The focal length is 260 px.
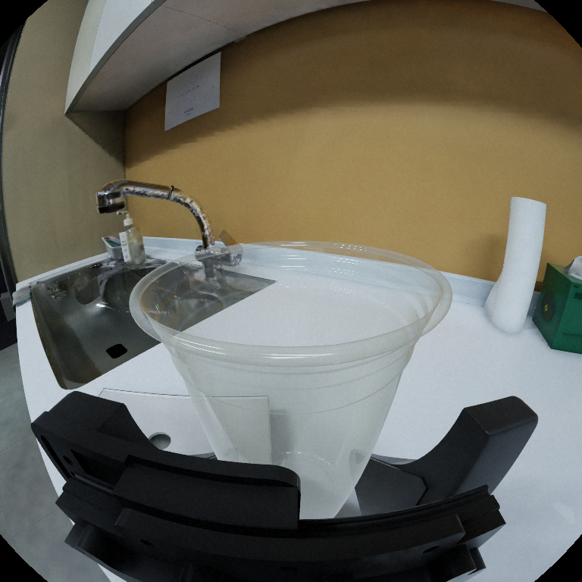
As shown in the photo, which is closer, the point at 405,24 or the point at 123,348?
the point at 405,24

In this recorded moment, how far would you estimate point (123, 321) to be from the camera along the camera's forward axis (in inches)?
32.47

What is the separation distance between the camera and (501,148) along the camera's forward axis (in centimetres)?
32.6

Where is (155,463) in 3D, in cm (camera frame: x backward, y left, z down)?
(-3.3, 2.2, 2.8)

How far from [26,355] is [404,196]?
0.754m

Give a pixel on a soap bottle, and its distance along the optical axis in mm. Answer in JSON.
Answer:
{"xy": [128, 242], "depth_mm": 774}

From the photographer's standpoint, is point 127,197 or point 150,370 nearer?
point 150,370

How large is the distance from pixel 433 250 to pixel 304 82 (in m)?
0.480

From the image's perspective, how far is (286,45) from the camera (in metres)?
0.451

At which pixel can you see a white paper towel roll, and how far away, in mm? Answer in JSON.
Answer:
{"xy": [524, 273], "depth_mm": 286}

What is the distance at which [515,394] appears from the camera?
8.06 inches

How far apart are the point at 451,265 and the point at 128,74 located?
1.118 meters

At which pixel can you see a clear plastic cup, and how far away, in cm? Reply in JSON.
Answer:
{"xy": [299, 427], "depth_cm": 5.2}

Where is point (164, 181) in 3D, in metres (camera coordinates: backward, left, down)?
(-0.844, 0.474, -0.411)

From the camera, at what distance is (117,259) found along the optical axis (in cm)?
91.3

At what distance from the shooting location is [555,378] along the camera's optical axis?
0.676 ft

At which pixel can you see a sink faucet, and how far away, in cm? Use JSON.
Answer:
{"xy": [114, 195], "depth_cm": 40.1}

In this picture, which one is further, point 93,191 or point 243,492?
point 93,191

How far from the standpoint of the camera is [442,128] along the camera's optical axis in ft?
1.230

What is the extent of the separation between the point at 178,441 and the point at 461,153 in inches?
23.44

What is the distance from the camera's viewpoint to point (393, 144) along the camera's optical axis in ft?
1.443
